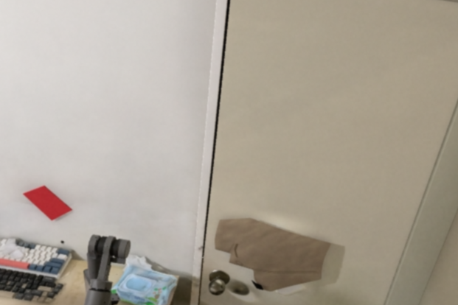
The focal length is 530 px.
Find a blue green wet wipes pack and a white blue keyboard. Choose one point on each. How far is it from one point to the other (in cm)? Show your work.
Blue green wet wipes pack: at (145, 292), depth ~ 168.4 cm
White blue keyboard: at (46, 267), depth ~ 172.4 cm
Offset across the image ~ 33.9 cm
Depth offset = 172.4 - 168.4 = 4.0 cm
Straight-line distance = sqrt(offset across the image**2 + depth offset**2) = sqrt(33.9**2 + 4.0**2) = 34.1 cm
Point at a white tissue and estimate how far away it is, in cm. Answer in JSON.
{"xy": [15, 249], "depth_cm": 175.1}
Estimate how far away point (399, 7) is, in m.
1.252
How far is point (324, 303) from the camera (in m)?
1.778
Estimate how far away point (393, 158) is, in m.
1.470
